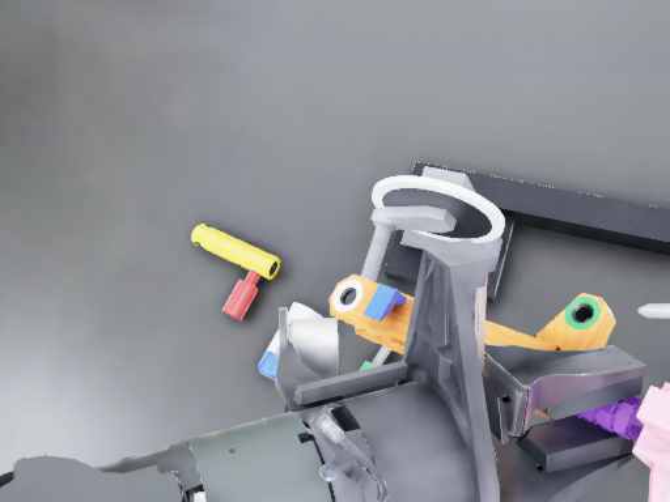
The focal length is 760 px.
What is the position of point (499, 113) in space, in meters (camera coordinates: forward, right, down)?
(0.597, 0.130, -0.109)

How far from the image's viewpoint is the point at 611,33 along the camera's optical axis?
0.602 meters

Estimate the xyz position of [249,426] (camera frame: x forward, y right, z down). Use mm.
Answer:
(262, -30, 61)

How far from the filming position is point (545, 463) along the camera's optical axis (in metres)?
0.301

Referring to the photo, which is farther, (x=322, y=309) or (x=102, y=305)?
(x=102, y=305)

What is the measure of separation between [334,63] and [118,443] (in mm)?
354

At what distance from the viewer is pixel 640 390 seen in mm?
306

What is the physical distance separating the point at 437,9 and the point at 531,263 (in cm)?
24.2

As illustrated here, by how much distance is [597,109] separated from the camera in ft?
1.907

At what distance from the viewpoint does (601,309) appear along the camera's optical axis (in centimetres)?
34.6

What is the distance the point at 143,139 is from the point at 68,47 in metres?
0.139

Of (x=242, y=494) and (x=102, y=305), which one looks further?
(x=102, y=305)

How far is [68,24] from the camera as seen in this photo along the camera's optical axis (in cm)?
72.6

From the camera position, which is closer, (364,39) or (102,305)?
(102,305)

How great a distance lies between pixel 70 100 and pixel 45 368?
9.82 inches

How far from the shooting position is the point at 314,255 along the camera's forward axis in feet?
1.920

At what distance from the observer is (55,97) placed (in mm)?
696
